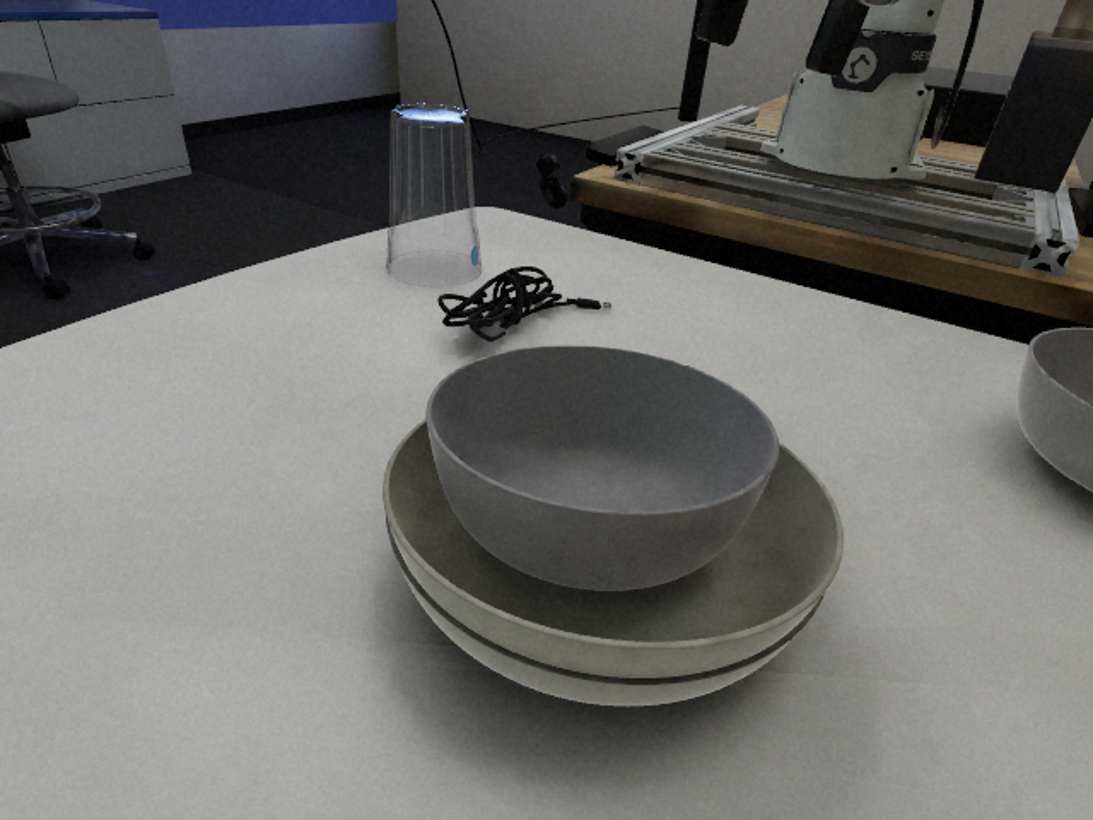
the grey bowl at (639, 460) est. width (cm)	15.5
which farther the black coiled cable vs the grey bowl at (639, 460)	black coiled cable
